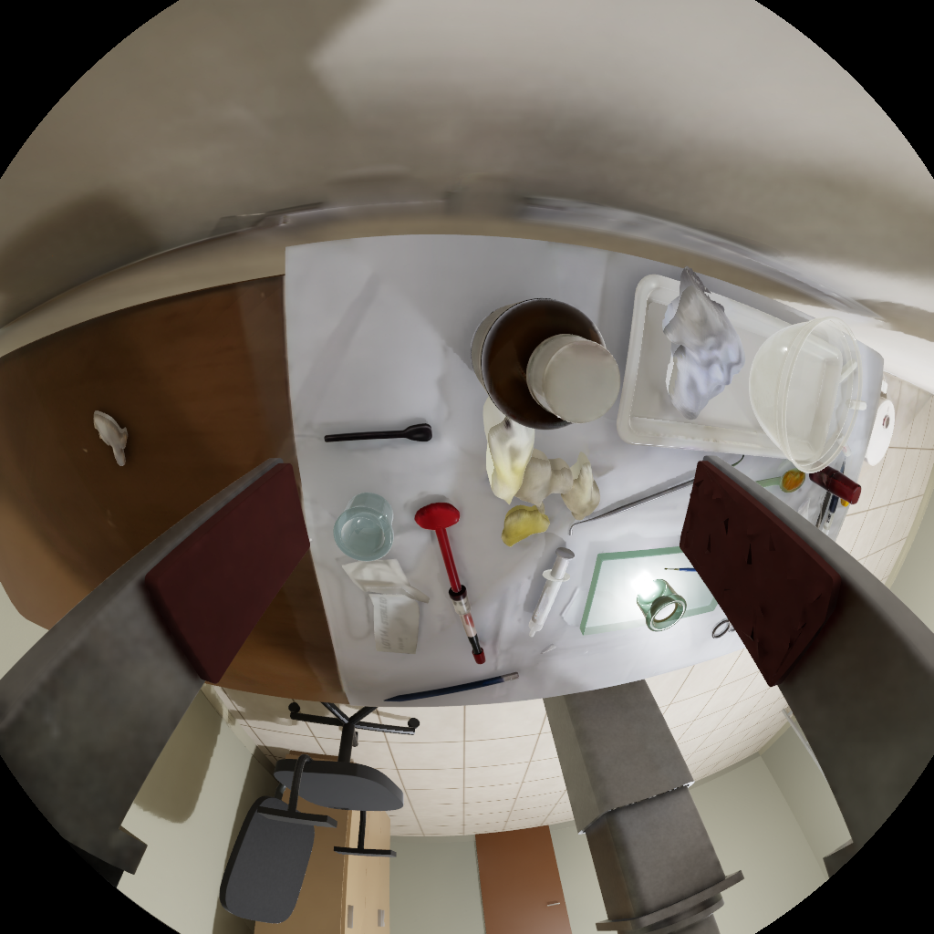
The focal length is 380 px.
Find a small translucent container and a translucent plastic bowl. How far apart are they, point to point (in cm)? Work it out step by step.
Small translucent container: pixel (368, 530), depth ≈ 23.1 cm
Translucent plastic bowl: pixel (808, 430), depth ≈ 21.0 cm
Offset across the image ≈ 33.7 cm
Depth offset = 23.1 - 21.0 = 2.1 cm
Straight-line distance = sqrt(offset across the image^2 + depth offset^2) = sqrt(33.7^2 + 2.1^2) = 33.8 cm
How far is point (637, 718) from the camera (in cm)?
42.3
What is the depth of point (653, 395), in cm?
22.1
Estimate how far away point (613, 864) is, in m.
0.25
